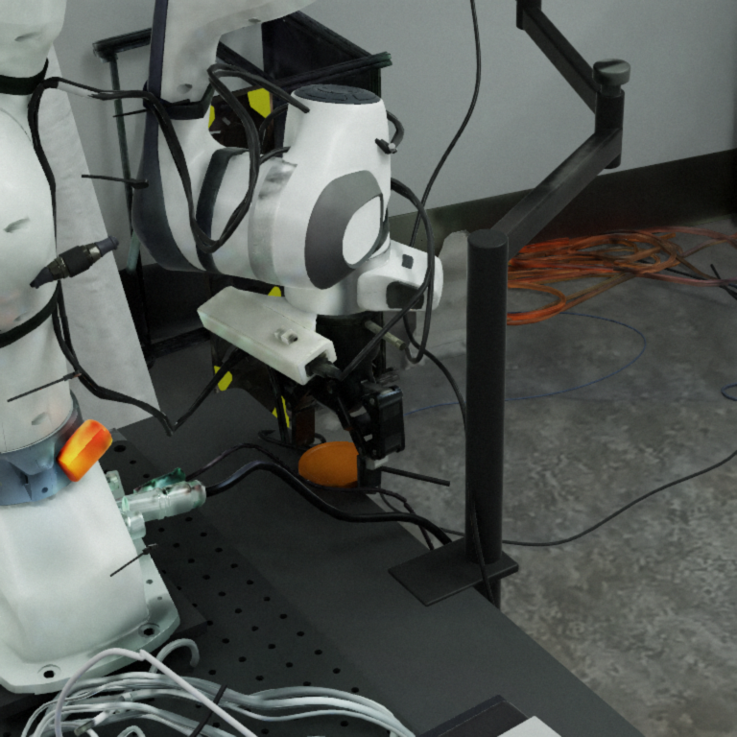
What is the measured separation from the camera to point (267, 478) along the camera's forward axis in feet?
5.120

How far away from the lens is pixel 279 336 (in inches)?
55.47

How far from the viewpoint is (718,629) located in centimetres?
267.1

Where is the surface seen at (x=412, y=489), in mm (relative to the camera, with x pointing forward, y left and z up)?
(2988, -73, -202)

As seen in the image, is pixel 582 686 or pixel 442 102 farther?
pixel 442 102

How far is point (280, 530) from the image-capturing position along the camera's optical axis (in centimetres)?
149.5

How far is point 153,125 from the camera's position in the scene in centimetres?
132.9

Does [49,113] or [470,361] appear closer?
[470,361]

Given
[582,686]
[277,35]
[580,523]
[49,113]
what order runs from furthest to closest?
[277,35] > [580,523] > [49,113] > [582,686]

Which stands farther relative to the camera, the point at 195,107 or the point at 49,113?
the point at 49,113

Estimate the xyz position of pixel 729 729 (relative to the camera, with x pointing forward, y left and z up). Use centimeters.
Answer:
(249.0, -50.1, -50.1)

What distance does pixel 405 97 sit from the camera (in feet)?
11.101

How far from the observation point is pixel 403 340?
339.8cm

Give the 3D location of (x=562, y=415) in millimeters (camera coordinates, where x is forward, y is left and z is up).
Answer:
(3169, -343, -82)

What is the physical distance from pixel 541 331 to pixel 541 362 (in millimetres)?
111

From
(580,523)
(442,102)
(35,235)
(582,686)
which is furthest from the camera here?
(442,102)

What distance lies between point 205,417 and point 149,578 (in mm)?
309

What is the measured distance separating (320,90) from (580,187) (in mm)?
217

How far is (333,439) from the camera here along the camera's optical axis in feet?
10.232

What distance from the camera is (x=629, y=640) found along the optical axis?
2654 millimetres

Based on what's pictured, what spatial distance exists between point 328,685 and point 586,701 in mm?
188

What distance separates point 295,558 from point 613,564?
142.6cm

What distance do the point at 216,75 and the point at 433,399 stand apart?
1.942m
